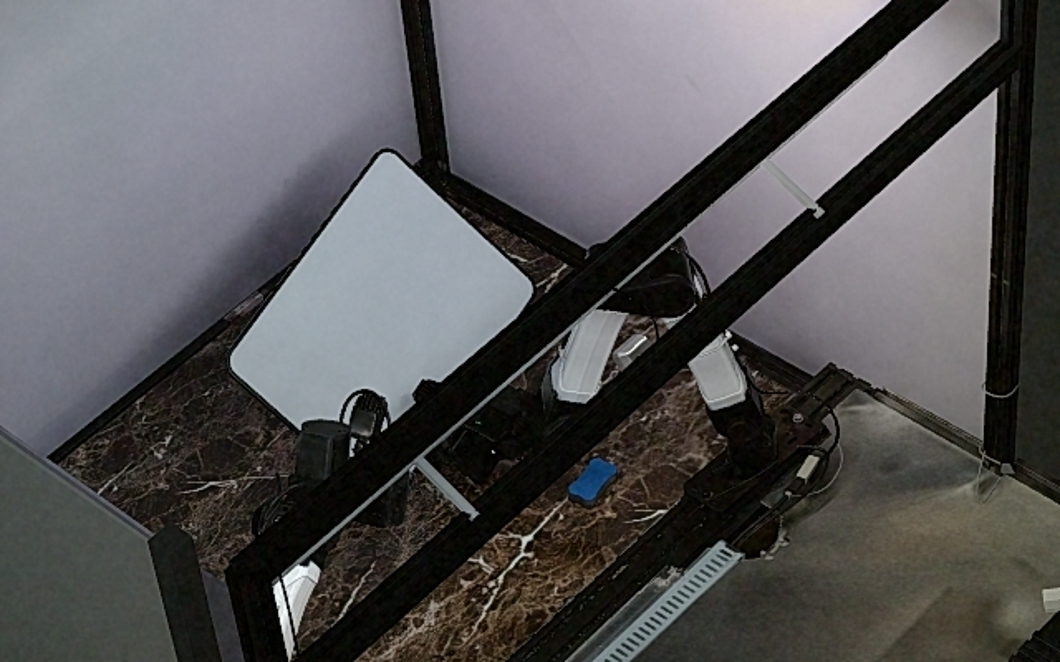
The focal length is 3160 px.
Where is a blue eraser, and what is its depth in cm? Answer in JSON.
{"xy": [602, 477], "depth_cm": 416.2}
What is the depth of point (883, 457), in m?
4.166
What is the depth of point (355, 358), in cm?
418.5
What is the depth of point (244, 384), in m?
4.089
